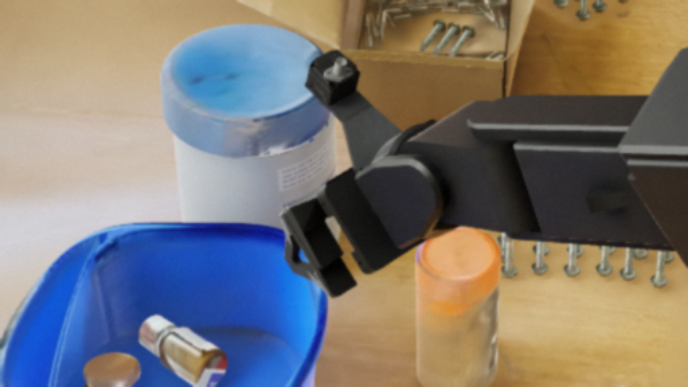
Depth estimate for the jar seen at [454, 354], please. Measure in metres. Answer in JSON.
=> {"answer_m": 1.50}
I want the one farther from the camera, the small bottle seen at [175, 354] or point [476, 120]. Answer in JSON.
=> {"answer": "small bottle seen at [175, 354]"}
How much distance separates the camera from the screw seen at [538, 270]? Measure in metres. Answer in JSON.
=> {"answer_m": 1.63}
